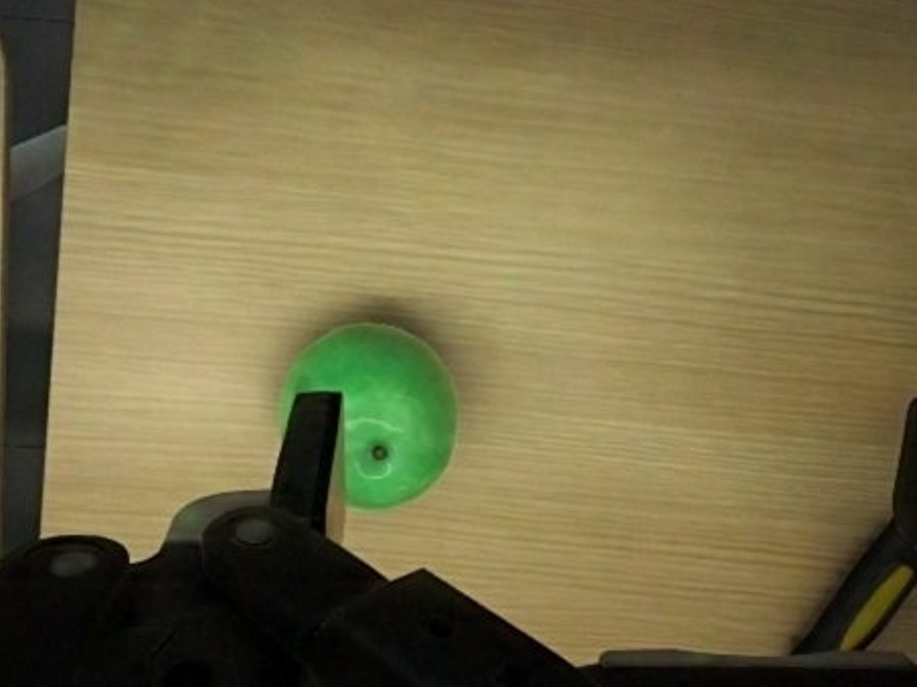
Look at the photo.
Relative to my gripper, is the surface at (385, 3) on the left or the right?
left
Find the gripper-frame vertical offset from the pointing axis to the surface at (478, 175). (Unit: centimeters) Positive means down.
2.8
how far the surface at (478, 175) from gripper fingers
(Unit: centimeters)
31.3
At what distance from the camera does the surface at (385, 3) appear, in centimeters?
45.9
